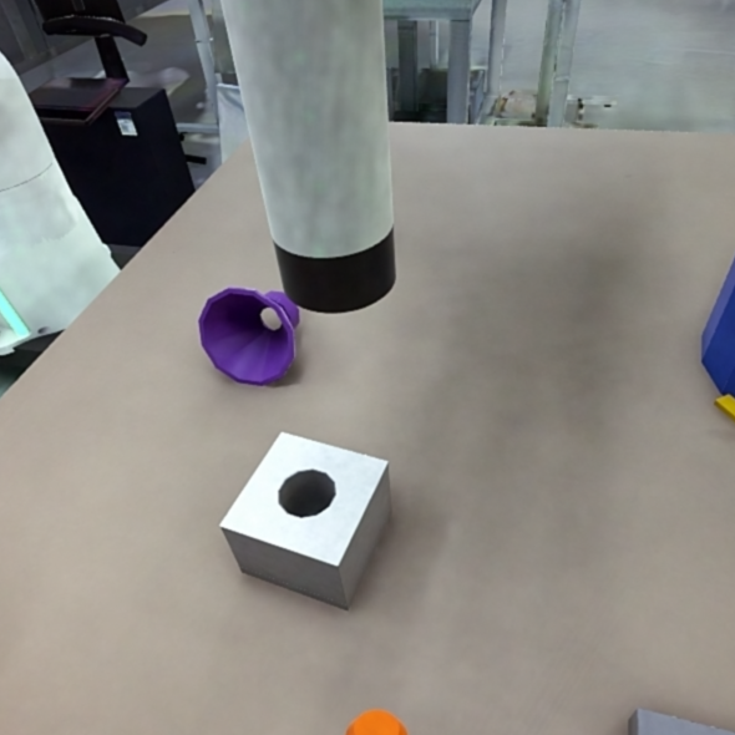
depth of the funnel at (254, 343)	0.375 meters
pixel (697, 349) z distance from camera	0.355 meters
depth at the block at (325, 556)	0.227 meters
measured depth of pixel (354, 425)	0.331 meters
nearest pick (pixel (19, 502), pixel (535, 690))	pixel (535, 690)
Distance (the block at (325, 556), pixel (697, 349))	0.266 meters
Distance (the funnel at (254, 343), pixel (535, 690))	0.249 meters
pixel (711, 430) observed depth	0.308 meters
